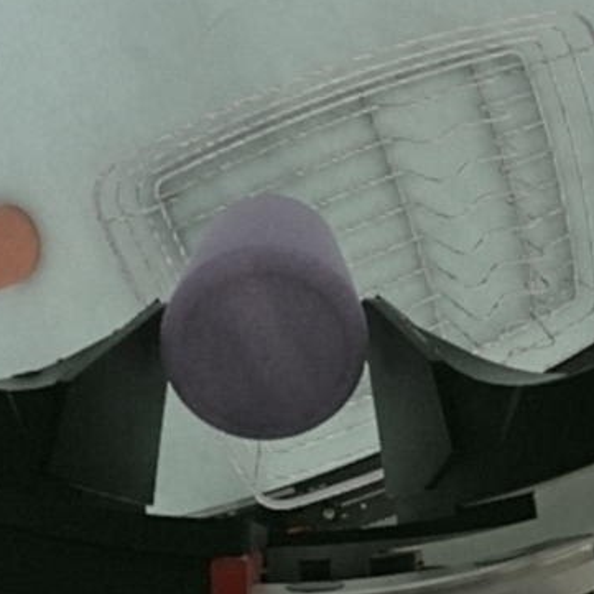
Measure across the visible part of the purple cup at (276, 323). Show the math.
Physical span ≈ 5.8 cm
Endpoints: (181, 276), (364, 368)
Span in the image = √((364 − 181)² + (368 − 276)²) = 205 px
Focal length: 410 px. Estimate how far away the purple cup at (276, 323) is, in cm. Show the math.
Depth = focal length × physical span ÷ span in the image = 410 × 5.8 ÷ 205 = 11.6 cm
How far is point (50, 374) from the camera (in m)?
0.08
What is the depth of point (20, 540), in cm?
2.6
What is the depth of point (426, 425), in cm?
8.4
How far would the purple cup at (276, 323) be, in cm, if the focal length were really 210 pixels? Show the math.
Depth = focal length × physical span ÷ span in the image = 210 × 5.8 ÷ 205 = 5.9 cm
